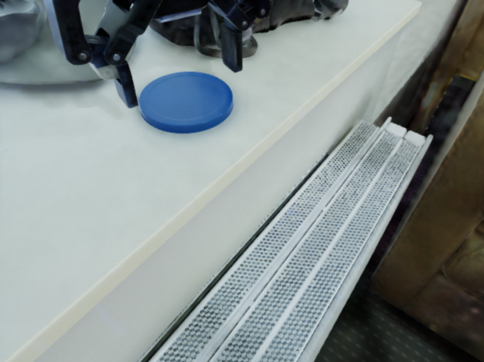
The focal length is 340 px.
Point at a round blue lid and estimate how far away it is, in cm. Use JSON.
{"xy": [180, 112], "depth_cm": 27.5}
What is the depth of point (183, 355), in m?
0.31
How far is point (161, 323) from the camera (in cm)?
31.1
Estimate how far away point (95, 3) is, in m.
0.36
